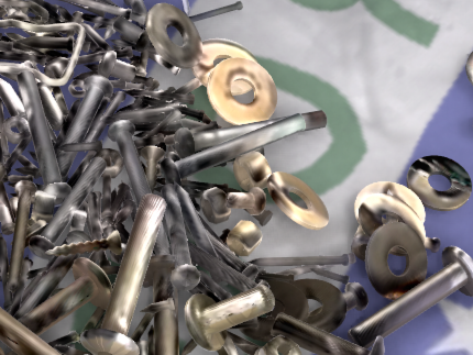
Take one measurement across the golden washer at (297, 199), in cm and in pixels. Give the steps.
Real span ≈ 1.6 cm
Edge pixels: (271, 174), (324, 226)
Span in pixels = sqrt((324 - 271)^2 + (226 - 174)^2) = 74 px
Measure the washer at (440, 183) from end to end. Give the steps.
Real span ≈ 1.5 cm
Edge pixels: (417, 160), (462, 205)
Span in pixels = sqrt((462 - 417)^2 + (205 - 160)^2) = 64 px
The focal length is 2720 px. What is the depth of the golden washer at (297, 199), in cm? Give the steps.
Distance = focal length * real span / span in pixels = 2720 * 1.6 / 74 = 58.8 cm
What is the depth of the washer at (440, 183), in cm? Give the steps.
Distance = focal length * real span / span in pixels = 2720 * 1.5 / 64 = 63.8 cm
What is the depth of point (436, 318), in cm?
59.0
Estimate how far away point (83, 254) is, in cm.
57.9
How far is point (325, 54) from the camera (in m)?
0.630
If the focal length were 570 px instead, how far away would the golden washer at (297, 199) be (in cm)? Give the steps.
Distance = focal length * real span / span in pixels = 570 * 1.6 / 74 = 12.3 cm
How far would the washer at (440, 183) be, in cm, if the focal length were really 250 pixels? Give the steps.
Distance = focal length * real span / span in pixels = 250 * 1.5 / 64 = 5.9 cm
